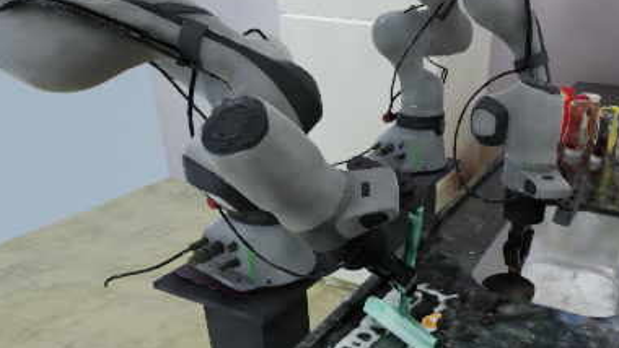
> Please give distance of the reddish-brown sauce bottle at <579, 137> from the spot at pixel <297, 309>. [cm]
94.7 centimetres
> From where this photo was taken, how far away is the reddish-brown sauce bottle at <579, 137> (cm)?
142.6 centimetres
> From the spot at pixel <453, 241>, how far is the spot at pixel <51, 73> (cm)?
71.1 centimetres
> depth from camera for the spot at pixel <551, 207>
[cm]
120.5 centimetres
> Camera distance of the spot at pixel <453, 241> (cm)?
104.2 centimetres
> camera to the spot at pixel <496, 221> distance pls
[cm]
110.8 centimetres
